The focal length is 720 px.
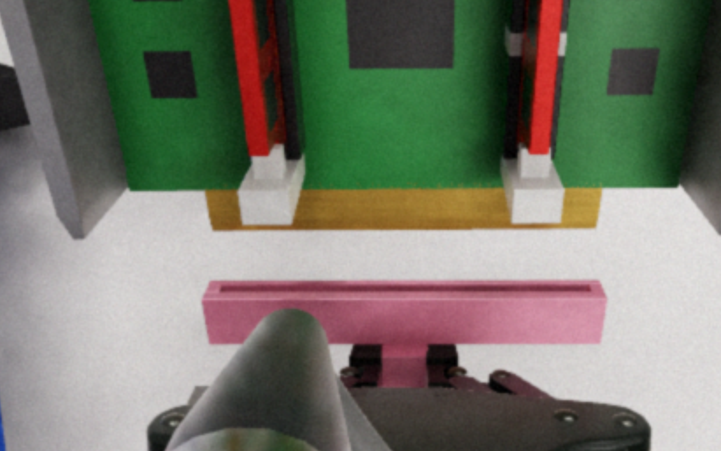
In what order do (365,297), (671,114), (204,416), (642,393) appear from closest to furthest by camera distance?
(204,416) < (671,114) < (365,297) < (642,393)

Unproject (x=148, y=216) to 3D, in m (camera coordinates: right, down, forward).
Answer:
(-0.083, -0.003, 0.292)

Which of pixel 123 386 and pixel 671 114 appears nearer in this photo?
pixel 671 114

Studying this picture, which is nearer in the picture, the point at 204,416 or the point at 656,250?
the point at 204,416

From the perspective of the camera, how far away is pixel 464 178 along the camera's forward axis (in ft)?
0.54

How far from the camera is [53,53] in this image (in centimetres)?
13.8

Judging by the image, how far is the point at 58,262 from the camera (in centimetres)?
29.1

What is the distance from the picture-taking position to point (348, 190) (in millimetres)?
168

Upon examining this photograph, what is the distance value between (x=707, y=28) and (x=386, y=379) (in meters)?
0.11

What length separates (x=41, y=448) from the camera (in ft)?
0.90

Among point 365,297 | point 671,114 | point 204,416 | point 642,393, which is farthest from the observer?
point 642,393

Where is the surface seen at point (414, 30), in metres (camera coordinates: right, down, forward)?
(0.012, -0.040, 0.151)

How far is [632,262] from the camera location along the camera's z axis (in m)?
0.27

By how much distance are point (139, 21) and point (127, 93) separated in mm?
16

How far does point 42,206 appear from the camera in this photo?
29.6 centimetres

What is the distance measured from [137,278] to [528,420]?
0.654ft

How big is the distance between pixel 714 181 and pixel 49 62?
5.06 inches

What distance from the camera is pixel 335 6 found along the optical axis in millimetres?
150

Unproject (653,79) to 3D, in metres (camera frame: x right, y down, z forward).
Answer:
(0.063, -0.031, 0.151)

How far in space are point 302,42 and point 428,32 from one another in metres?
0.03

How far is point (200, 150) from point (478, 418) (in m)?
0.09

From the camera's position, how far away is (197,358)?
278 millimetres

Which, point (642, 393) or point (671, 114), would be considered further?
point (642, 393)
